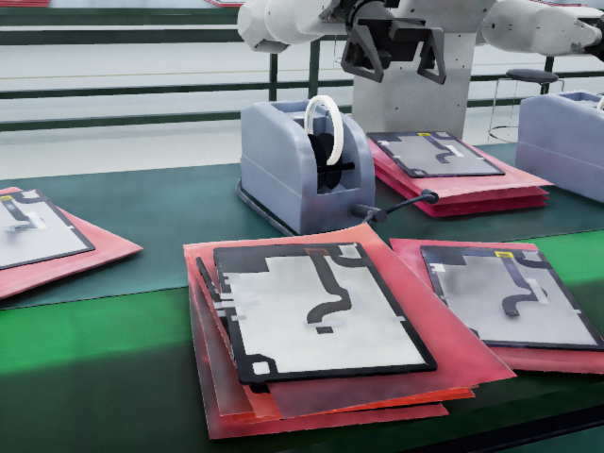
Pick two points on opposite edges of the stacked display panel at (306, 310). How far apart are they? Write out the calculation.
True size ≈ 15.1 cm
Opposite edges: (226, 317), (398, 303)
Size in pixels = √((398 - 226)² + (317 - 303)²) = 173 px
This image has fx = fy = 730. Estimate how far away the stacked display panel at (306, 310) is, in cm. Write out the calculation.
Depth = focal length · true size / size in pixels = 730 · 15.1 / 173 = 63.7 cm
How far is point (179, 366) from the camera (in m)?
0.663
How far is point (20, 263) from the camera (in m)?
0.806
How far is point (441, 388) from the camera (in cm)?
53.5
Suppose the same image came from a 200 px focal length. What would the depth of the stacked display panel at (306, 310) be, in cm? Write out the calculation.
Depth = focal length · true size / size in pixels = 200 · 15.1 / 173 = 17.5 cm
